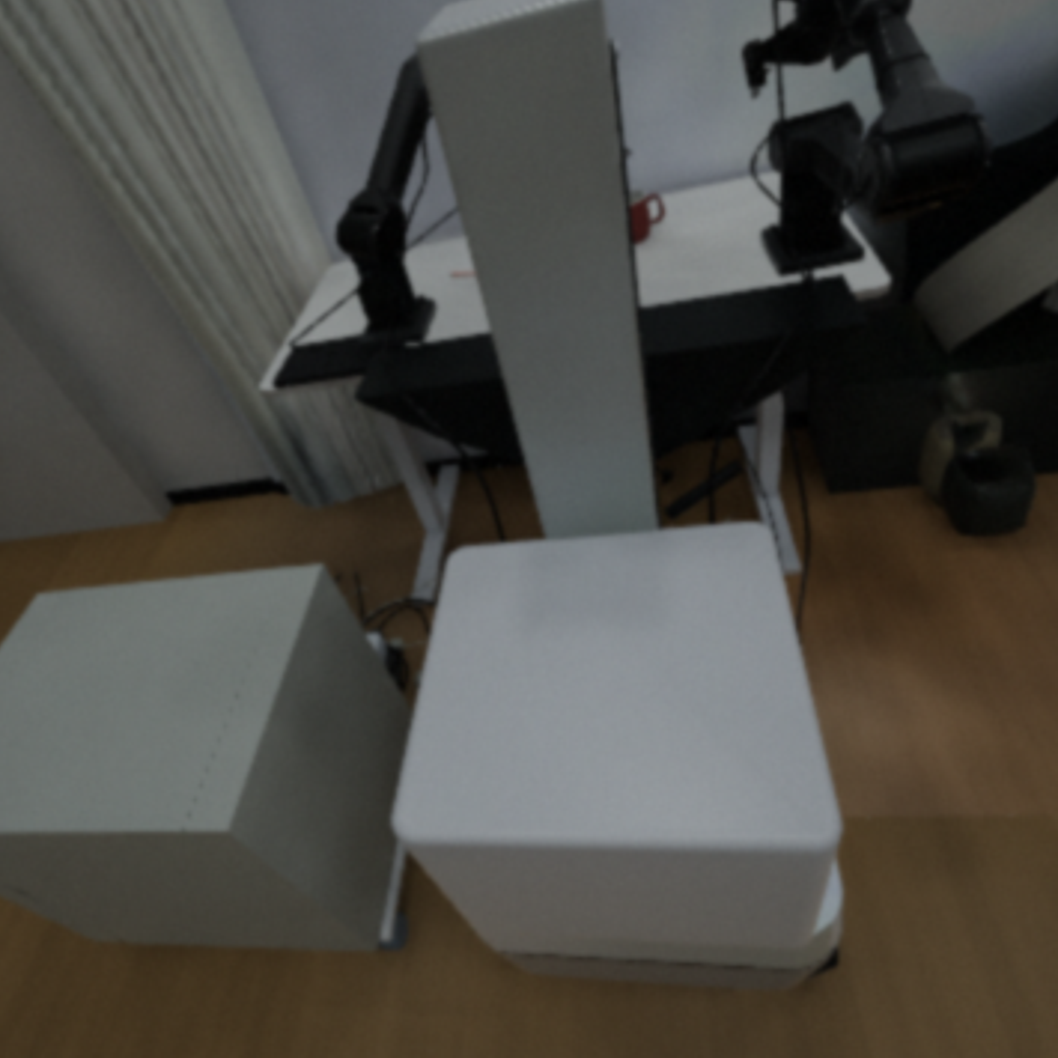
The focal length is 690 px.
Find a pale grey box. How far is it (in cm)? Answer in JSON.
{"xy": [117, 794], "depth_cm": 93.8}
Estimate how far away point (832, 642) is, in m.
1.542
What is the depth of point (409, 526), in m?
2.168
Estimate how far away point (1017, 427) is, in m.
1.642
